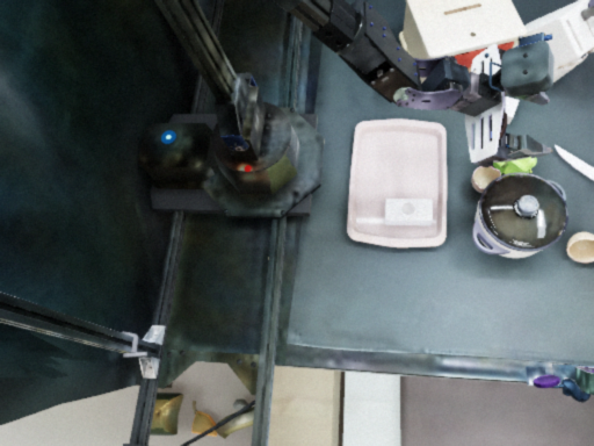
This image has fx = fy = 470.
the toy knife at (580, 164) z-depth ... 0.724 m.
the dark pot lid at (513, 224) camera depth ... 0.638 m.
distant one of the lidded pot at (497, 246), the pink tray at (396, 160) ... The pink tray.
